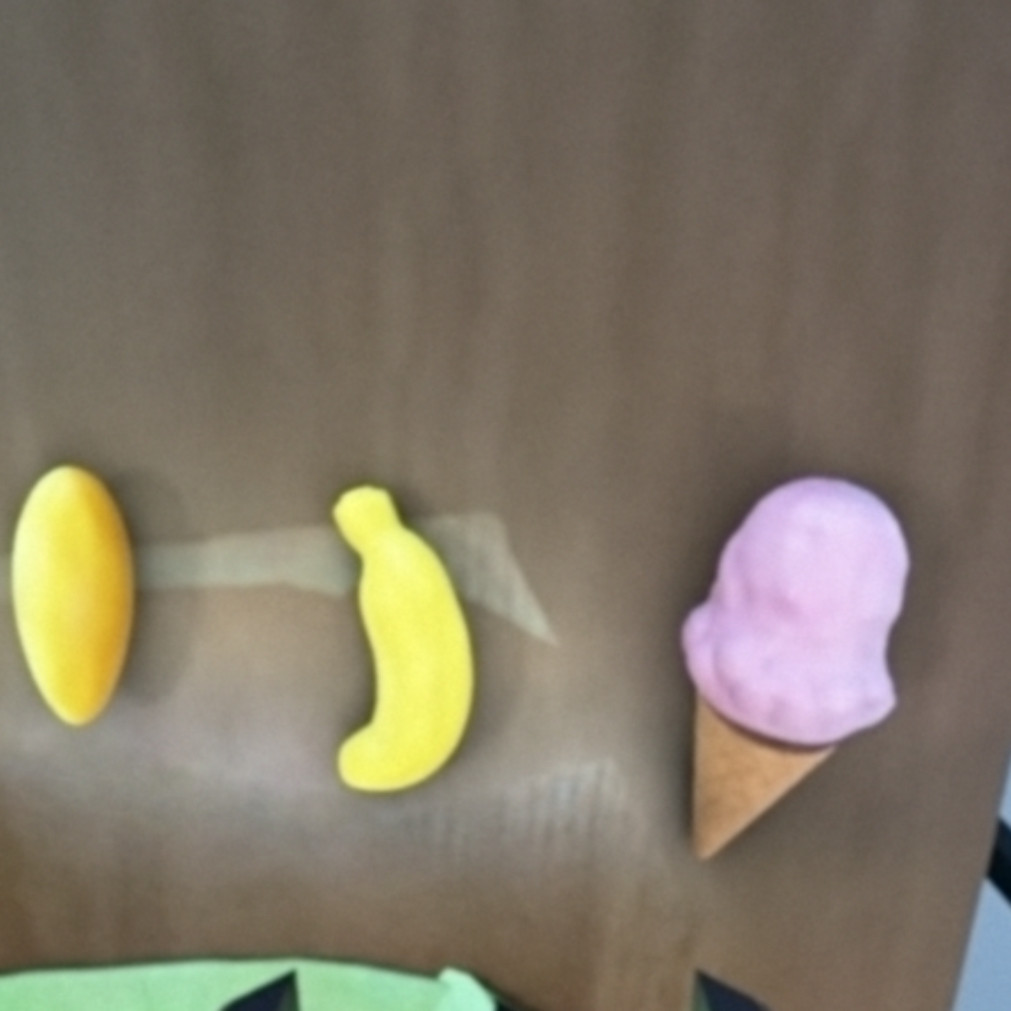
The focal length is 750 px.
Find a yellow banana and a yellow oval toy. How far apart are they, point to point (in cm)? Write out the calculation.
Yellow banana: at (409, 642), depth ~ 16.0 cm
Yellow oval toy: at (81, 585), depth ~ 15.7 cm
Gap in the image plane ~ 6.9 cm
Depth gap = 16.0 - 15.7 = 0.3 cm
Straight-line distance = sqrt(gap in the image plane**2 + depth gap**2) = sqrt(6.9**2 + 0.3**2) = 6.9 cm
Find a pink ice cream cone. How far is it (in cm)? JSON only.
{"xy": [833, 541], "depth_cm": 14.1}
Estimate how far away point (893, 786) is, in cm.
19.4
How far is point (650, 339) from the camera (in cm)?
16.3
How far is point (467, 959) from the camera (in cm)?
20.9
